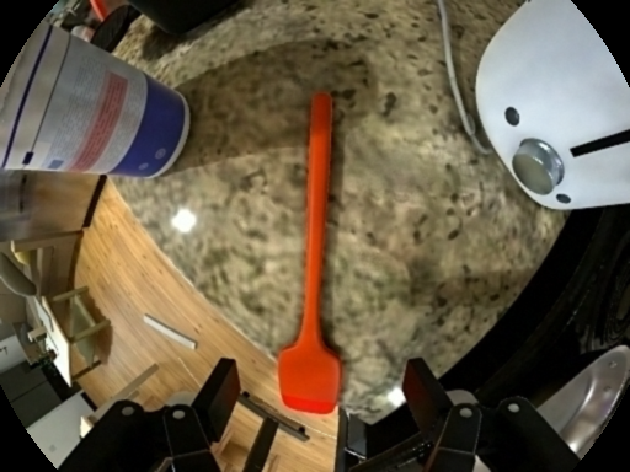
* **the spot at (239, 124) camera distance (cm):** 20.7
* **camera depth of the spot at (111, 166) (cm):** 14.9
* **3D dist the spot at (345, 374) to the red utensil located at (299, 381) (cm):** 4.8
* **the spot at (314, 247) depth estimate (cm):** 19.5
* **camera depth of the red utensil located at (299, 381) (cm):** 21.9
* **distance camera to the spot at (282, 132) (cm):** 20.2
* **depth of the spot at (343, 325) (cm):** 21.5
